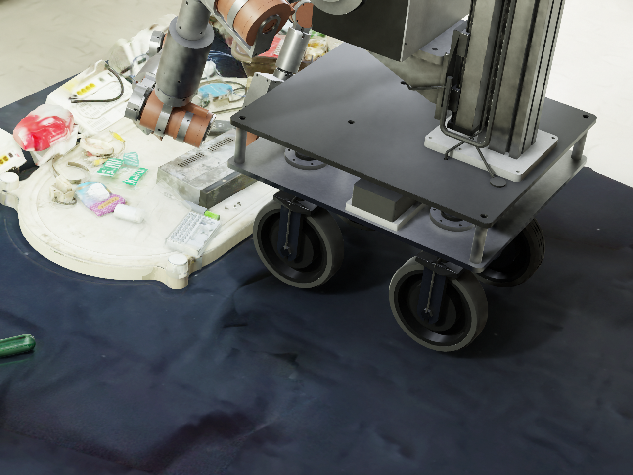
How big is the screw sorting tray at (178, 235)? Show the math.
Physical size: about 16.2 cm
Edge pixels: (143, 198), (208, 244)
Size in the image = sqrt((208 - 143)^2 + (244 - 198)^2) = 80 px
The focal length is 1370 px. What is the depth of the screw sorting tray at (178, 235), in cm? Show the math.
Depth = focal length * physical size / size in the image = 1370 * 16.2 / 80 = 277.4 cm
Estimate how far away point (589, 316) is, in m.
2.715
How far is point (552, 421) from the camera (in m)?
2.449
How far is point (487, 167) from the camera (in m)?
2.361
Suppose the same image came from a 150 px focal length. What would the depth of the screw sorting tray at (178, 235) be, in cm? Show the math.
Depth = focal length * physical size / size in the image = 150 * 16.2 / 80 = 30.4 cm
